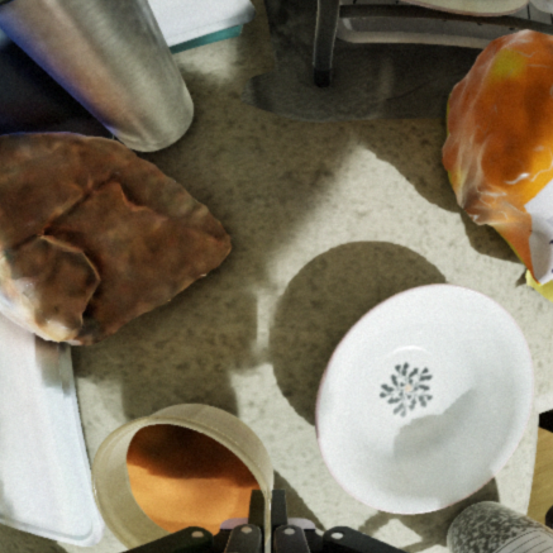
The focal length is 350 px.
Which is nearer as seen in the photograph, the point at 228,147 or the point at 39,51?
the point at 39,51

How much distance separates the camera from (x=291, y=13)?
279mm

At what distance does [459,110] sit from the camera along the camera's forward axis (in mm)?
219

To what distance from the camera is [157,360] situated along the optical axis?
257mm

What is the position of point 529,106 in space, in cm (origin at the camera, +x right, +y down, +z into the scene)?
(13.4, -8.8, 13.7)

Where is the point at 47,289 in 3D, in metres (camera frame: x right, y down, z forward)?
(-0.148, 0.009, 0.195)

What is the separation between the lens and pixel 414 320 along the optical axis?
0.230 meters

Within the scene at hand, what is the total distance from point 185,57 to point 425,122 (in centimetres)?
23.0

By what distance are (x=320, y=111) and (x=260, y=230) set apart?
112mm

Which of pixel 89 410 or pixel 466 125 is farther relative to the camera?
pixel 89 410

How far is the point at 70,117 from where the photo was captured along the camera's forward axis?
0.680 feet

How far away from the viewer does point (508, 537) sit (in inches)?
6.31

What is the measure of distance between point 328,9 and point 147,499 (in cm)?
33.6

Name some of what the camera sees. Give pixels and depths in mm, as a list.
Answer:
- white bowl (465, 391): 231 mm
- brown plastic bag (89, 214): 207 mm

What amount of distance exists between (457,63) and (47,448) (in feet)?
1.684

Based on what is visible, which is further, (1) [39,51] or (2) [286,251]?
(2) [286,251]

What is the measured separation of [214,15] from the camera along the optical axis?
0.257 metres

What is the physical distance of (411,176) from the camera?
26.3 centimetres
